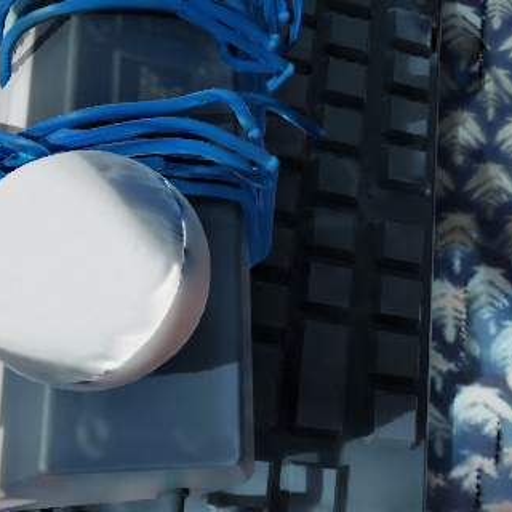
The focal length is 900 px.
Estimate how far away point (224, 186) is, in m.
0.218
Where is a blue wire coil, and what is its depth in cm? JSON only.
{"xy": [263, 58], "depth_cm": 24.2}
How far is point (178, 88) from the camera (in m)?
0.228
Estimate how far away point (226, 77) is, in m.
0.236
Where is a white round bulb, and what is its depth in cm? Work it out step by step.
Location: (76, 284)
Endpoints: (90, 150), (90, 390)
Apparent size = 390 - 150 = 240 px
Real size ≈ 4.4 cm
Distance = focal length · real size / apparent size = 900 · 4.4 / 240 = 16.5 cm
